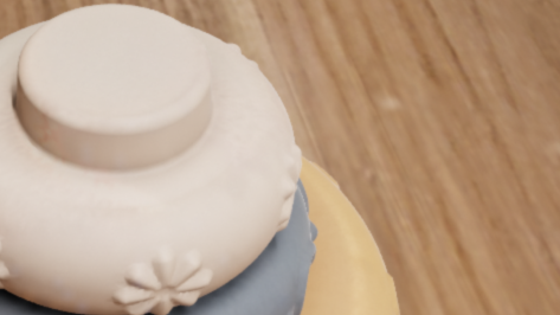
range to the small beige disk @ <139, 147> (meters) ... 0.153
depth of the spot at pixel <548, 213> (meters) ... 0.235
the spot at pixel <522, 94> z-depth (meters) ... 0.260
